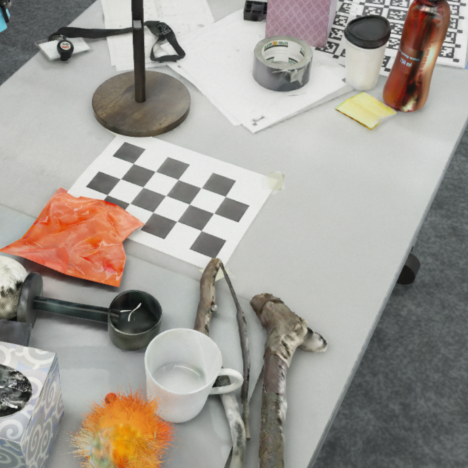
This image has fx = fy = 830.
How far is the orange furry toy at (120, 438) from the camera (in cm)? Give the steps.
True span ≈ 9.2 cm
Opposite edges: (82, 428), (162, 451)
Span in the image = √((162 − 82)² + (451 − 428)²) = 83 px
Distance from the camera = focal length × true span / span in the image = 830 × 9.2 / 83 = 92.0 cm
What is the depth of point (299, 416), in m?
0.991
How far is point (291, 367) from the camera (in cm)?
104.1
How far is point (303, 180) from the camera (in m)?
1.285
